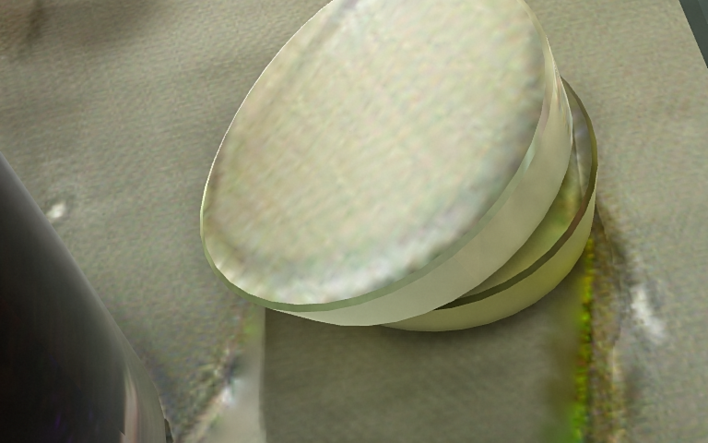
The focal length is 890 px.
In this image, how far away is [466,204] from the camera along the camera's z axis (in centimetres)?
12.9

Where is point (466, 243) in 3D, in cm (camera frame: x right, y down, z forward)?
(1.6, 0.3, 12.7)

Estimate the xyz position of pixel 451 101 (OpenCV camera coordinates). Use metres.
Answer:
(0.015, -0.018, 0.137)

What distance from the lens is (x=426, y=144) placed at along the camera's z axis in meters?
0.136

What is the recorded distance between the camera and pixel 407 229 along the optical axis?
13.0 cm

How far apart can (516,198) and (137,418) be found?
0.068m

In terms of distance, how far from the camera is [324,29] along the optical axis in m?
0.155

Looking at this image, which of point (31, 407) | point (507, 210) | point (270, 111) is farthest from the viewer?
point (270, 111)

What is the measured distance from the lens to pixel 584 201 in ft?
0.490

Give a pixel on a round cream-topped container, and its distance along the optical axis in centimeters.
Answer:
(446, 139), 13.4 centimeters

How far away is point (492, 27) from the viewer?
139 mm

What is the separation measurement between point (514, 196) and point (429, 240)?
0.014 m

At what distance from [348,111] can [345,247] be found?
0.98 inches

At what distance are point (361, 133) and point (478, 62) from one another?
0.84 inches

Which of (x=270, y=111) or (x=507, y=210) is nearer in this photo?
(x=507, y=210)

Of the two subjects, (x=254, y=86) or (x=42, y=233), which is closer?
(x=42, y=233)

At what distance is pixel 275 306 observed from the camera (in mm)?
134

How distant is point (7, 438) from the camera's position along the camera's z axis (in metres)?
0.096
